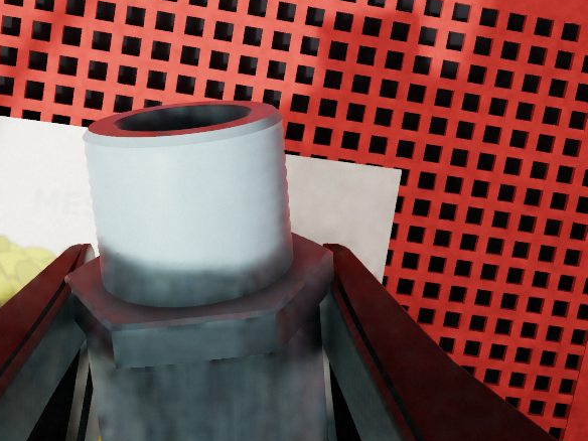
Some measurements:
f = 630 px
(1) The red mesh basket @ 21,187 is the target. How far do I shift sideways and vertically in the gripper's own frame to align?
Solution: left by 54 millimetres, down by 33 millimetres
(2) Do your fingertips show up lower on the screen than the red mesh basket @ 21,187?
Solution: yes
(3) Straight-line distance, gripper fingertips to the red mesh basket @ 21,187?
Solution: 95 millimetres
